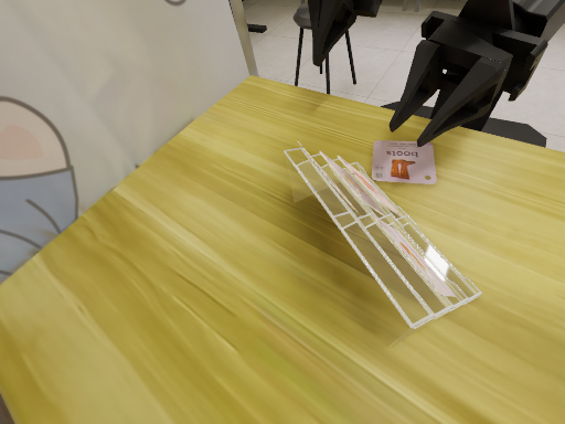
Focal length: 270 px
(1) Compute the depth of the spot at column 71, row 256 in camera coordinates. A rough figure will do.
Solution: 36 cm
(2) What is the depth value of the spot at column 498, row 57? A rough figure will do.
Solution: 22 cm
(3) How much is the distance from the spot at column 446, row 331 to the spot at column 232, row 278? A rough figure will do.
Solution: 22 cm
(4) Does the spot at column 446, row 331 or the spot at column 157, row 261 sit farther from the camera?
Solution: the spot at column 157, row 261
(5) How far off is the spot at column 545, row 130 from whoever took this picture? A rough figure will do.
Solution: 130 cm
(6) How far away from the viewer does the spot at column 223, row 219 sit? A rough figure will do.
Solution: 36 cm
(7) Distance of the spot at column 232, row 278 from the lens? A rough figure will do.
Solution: 31 cm
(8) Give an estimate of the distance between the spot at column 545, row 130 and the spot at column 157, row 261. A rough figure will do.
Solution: 180 cm
